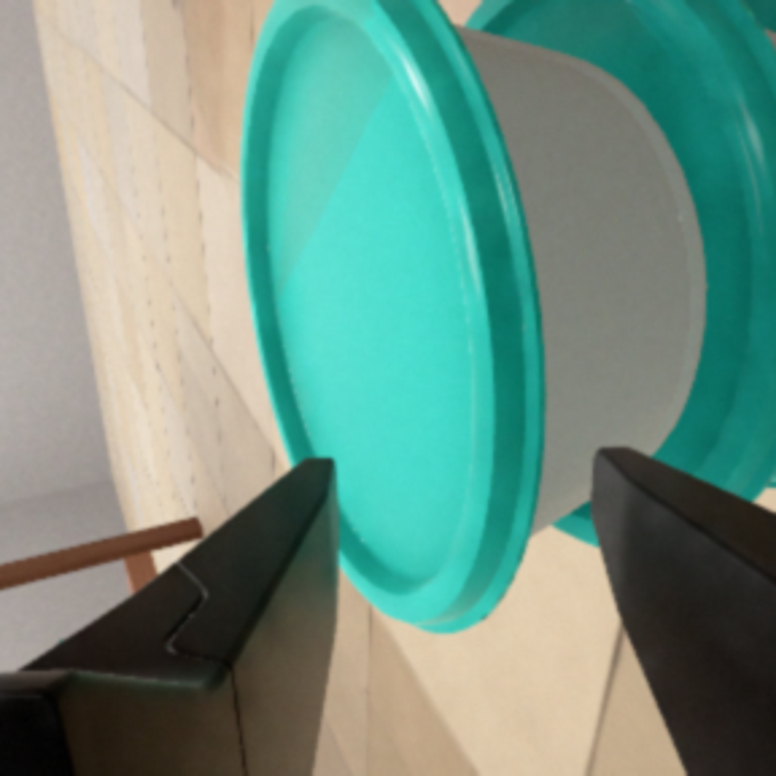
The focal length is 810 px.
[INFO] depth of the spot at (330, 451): 216 mm.
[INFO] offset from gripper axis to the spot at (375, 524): 11 mm to the left and 50 mm down.
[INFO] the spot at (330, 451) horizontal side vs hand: Left.
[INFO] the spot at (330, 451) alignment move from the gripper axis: 23 mm to the left and 44 mm down.
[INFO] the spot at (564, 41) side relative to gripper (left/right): Right.
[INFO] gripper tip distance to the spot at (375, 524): 88 mm.
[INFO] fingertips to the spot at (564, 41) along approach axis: 104 mm.
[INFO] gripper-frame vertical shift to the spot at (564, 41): 57 mm up.
